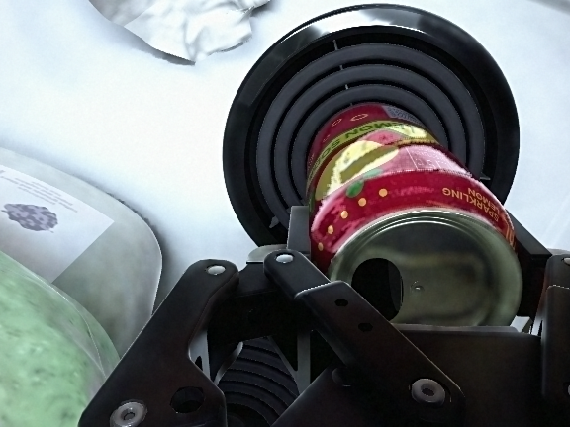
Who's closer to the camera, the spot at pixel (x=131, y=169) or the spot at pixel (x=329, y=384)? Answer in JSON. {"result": "spot at pixel (x=329, y=384)"}
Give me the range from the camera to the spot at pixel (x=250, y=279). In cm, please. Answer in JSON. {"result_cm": 12.2}
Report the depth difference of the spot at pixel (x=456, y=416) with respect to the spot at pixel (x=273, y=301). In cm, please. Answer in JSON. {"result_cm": -5.2}
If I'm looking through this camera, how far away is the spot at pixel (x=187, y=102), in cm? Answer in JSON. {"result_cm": 28.3}
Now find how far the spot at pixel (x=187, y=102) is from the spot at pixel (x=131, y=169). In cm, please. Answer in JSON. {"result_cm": 6.2}
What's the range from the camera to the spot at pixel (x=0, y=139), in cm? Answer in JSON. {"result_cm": 29.8}
